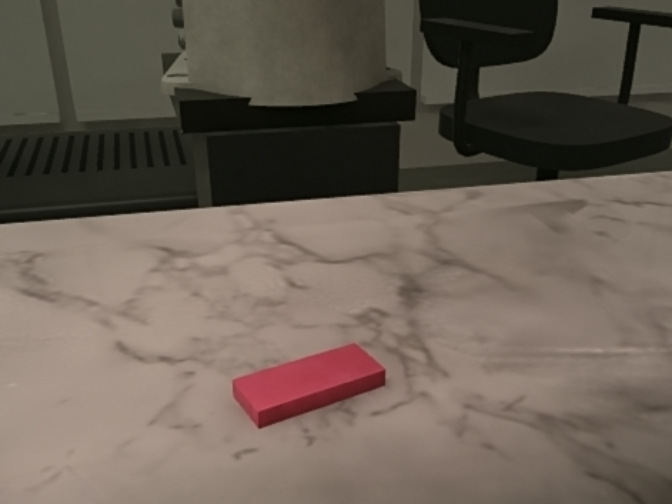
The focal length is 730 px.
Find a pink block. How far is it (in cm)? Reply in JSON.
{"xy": [270, 394], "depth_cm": 21.0}
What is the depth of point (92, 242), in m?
0.32
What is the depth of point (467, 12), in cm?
172.4
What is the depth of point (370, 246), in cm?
32.5
